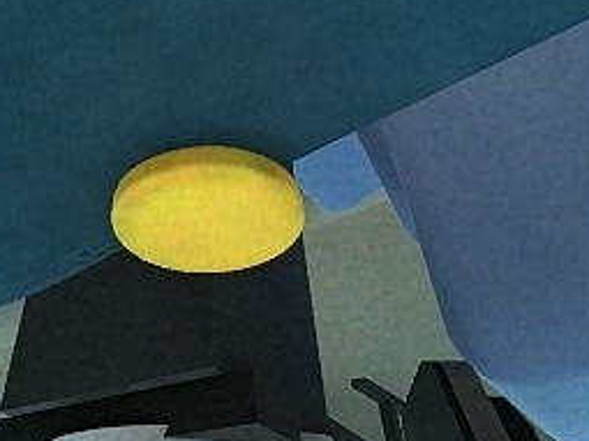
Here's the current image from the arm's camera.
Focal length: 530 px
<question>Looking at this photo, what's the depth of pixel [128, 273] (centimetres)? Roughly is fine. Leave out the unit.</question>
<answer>29</answer>
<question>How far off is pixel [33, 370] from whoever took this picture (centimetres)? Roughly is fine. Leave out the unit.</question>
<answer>28</answer>
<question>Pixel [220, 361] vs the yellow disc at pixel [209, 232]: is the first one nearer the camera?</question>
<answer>no</answer>
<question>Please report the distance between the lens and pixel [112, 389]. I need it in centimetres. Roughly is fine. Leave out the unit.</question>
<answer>26</answer>
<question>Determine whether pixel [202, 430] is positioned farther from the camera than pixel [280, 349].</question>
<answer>no</answer>
